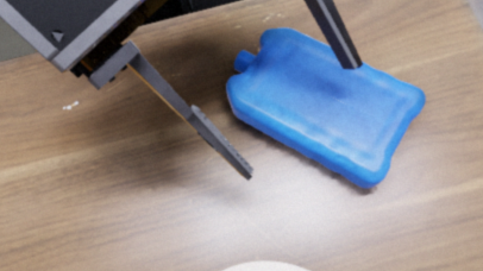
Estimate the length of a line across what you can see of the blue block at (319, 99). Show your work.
Physical size ≈ 13.8 cm
Opposite edges: (238, 55), (399, 143)
Apparent size = √((399 − 238)² + (143 − 55)²) = 183 px
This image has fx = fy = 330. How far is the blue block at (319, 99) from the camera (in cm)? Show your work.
Depth = focal length × physical size / apparent size = 330 × 13.8 / 183 = 24.9 cm
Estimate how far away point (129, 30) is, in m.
0.15
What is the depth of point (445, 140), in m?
0.25
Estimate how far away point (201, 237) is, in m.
0.24
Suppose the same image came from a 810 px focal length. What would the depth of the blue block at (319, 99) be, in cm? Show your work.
Depth = focal length × physical size / apparent size = 810 × 13.8 / 183 = 61.1 cm
